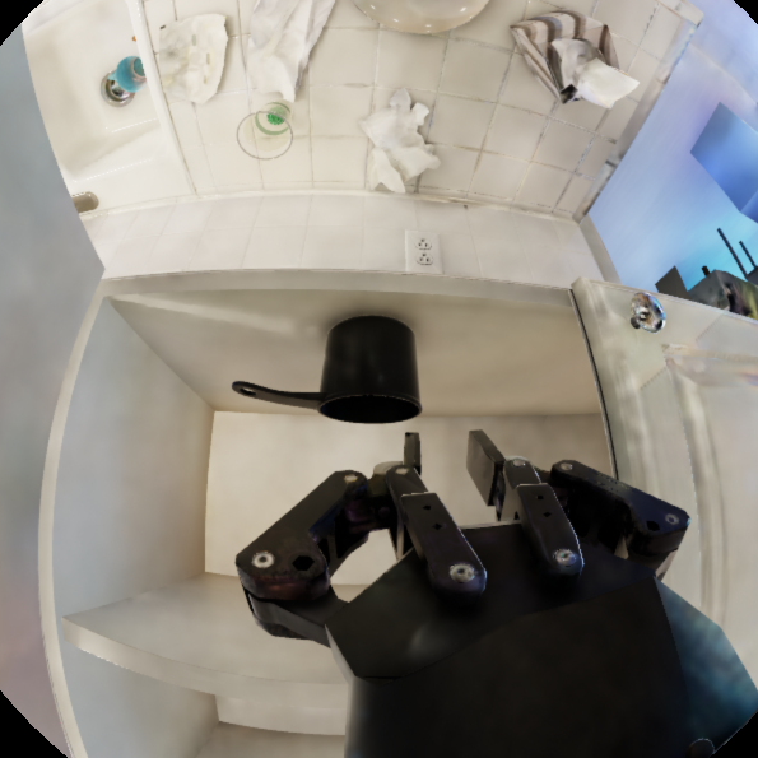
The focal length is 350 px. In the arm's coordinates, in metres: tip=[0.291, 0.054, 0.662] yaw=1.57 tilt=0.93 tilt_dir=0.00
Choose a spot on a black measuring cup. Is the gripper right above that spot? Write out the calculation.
Black measuring cup: at (373, 390)
Where the gripper would land: (397, 60)
Gap right in the image ~ -0.034 m
Gap up in the image ~ -0.034 m
Image right, in the arm's axes = (cos(yaw), sin(yaw)) = (cos(1.57), sin(1.57)) = (0.001, 1.000)
Image up, in the arm's axes = (-sin(yaw), cos(yaw)) = (-1.000, 0.001)
Move = gap right * image right + gap up * image up = -0.034 * (0.001, 1.000) + (-0.034) * (-1.000, 0.001) = (0.034, -0.034) m
Target = tip + move = (0.291, 0.054) + (0.034, -0.034) = (0.325, 0.020) m
Length of the move = sqrt(0.034**2 + (-0.034)**2) = 0.048 m
Lined up (within 0.02 m)? 0.048 >= 0.02, so no
